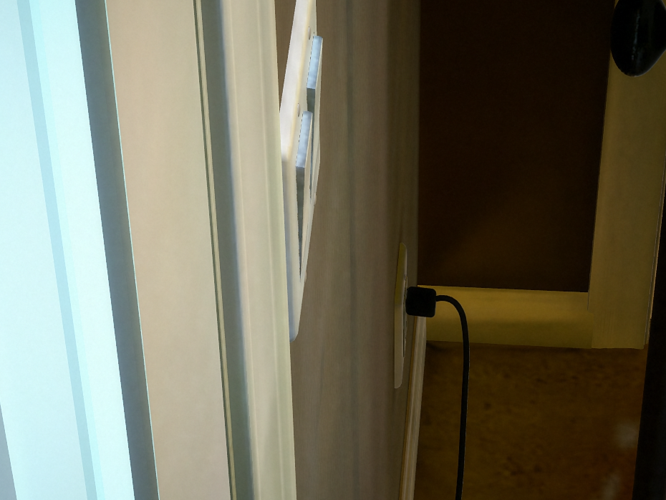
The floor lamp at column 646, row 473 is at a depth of 143 centimetres.
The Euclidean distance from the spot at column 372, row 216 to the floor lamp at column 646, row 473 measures 30 centimetres.
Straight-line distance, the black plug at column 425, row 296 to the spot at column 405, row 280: 2 centimetres.
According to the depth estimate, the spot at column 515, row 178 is 238 centimetres from the camera.
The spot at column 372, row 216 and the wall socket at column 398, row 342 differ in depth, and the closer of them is the spot at column 372, row 216.
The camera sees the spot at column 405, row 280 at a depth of 206 centimetres.
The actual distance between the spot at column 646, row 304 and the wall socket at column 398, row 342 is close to 50 centimetres.
